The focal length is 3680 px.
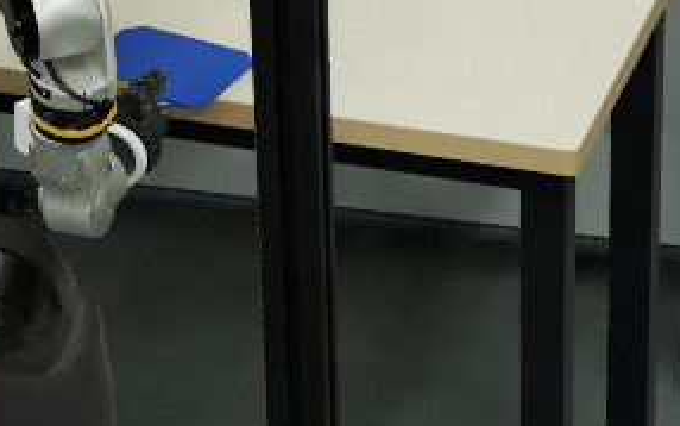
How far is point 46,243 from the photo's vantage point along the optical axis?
10.490ft

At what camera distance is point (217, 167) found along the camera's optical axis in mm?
4322

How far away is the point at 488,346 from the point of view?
13.822ft

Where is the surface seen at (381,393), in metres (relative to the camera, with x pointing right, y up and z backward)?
(0.047, -0.203, -4.137)

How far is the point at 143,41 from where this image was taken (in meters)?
3.240

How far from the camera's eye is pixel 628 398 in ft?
11.851

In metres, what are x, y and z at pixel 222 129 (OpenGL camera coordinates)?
(-0.102, 0.072, -3.209)

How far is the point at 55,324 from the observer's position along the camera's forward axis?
3253mm

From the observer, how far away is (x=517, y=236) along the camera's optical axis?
167.31 inches

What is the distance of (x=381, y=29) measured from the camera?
325.8cm

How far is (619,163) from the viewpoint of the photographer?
347.7 cm

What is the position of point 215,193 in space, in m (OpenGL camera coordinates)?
(-0.147, 0.022, -4.338)
